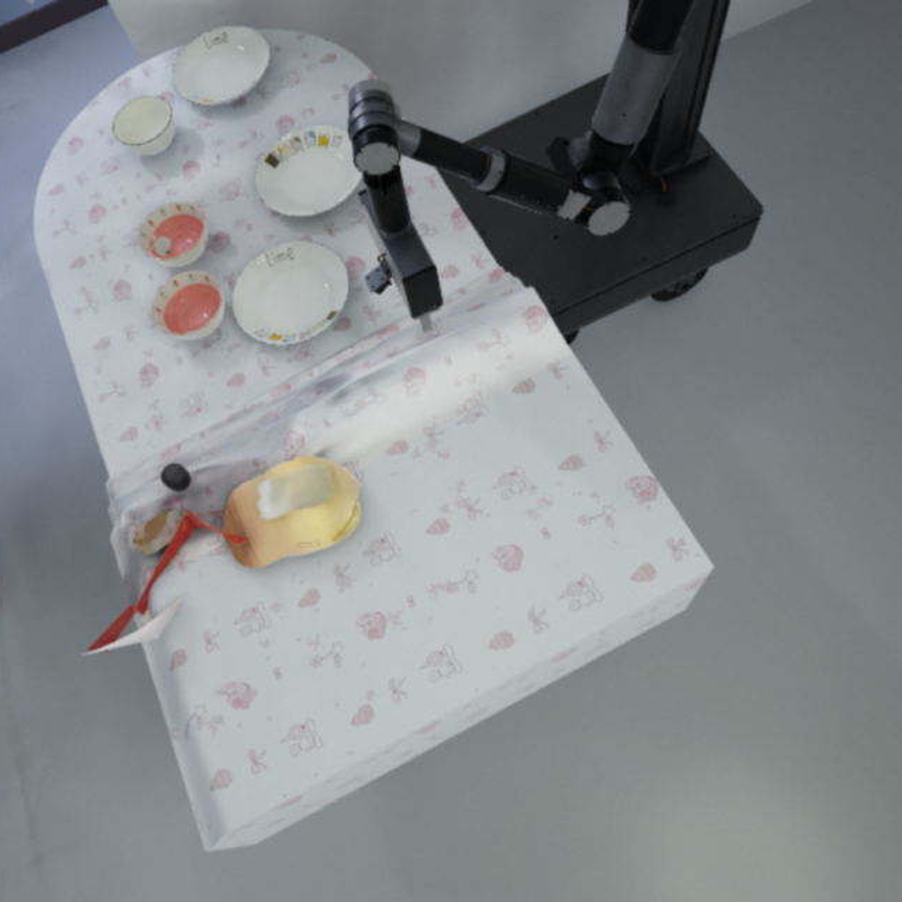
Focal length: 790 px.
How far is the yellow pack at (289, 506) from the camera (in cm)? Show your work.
Physical span: about 12.8 cm
Edge pixels: (276, 466), (305, 553)
Apparent span = sqrt((305 - 276)^2 + (553 - 466)^2) = 92 px
Depth = focal length * physical span / apparent span = 790 * 12.8 / 92 = 109.9 cm
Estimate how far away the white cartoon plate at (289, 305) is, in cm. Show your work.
Physical span: about 20.3 cm
Edge pixels: (240, 326), (341, 259)
Apparent span = sqrt((341 - 240)^2 + (326 - 259)^2) = 121 px
Depth = focal length * physical span / apparent span = 790 * 20.3 / 121 = 132.5 cm
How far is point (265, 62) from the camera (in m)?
1.538
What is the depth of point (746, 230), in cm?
167.4
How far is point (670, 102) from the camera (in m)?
1.513
